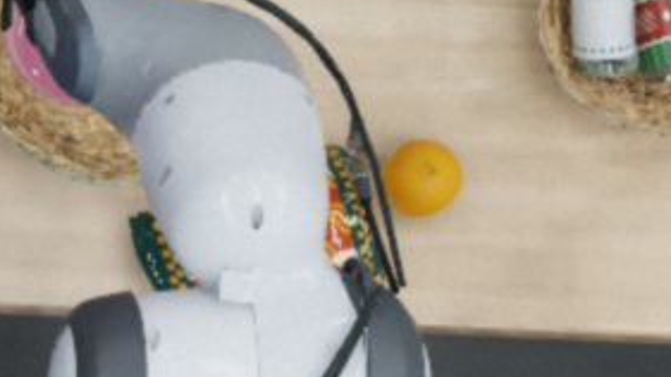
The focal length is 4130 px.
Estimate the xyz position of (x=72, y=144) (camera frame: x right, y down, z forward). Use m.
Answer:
(-0.184, -0.031, 2.892)

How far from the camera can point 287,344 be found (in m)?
2.33

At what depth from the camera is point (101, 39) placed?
7.972 ft

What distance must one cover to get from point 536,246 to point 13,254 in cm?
38.0

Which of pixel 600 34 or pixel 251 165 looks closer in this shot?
pixel 251 165

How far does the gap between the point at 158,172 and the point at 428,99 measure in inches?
26.17

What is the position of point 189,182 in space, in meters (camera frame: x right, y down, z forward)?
(-0.082, -0.003, 2.334)

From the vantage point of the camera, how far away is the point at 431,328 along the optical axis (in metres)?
2.98

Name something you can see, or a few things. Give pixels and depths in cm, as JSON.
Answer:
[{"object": "orange fruit", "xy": [421, 175], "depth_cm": 293.1}, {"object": "spice bottle", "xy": [595, 36], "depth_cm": 295.4}]

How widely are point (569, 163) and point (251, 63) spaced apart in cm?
66.4

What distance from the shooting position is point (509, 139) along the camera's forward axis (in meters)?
3.01

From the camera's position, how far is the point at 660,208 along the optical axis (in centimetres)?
301.8

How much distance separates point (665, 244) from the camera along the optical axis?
3.01 metres

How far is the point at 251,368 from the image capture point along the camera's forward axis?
2323mm

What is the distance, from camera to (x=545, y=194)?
9.857ft

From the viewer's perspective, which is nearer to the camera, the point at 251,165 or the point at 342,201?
the point at 251,165

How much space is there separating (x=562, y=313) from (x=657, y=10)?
0.752ft
